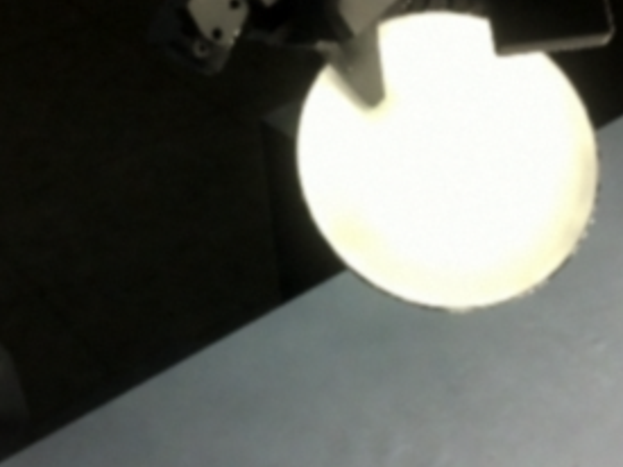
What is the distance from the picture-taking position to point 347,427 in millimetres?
871

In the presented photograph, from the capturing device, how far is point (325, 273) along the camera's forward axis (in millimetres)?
1260

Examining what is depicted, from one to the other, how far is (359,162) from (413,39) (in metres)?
0.081

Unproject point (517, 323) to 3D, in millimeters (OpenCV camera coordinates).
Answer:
(165, 71, 945)

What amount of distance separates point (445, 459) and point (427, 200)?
232 mm

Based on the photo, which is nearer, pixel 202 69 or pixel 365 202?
pixel 202 69

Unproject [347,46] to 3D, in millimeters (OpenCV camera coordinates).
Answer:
(21, -106, 673)

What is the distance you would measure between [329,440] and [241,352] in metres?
0.120

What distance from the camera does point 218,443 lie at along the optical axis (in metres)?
0.869

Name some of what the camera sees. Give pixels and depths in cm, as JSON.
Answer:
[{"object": "white plate", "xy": [461, 162], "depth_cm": 70.3}]

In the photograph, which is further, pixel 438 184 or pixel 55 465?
pixel 55 465

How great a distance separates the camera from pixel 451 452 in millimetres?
844

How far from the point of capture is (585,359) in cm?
90.7

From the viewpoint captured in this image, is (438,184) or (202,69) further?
(438,184)

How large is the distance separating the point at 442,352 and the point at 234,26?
0.398 m

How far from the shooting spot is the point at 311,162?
679 millimetres

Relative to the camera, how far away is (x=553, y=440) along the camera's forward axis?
84.5 cm

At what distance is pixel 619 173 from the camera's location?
109.5cm
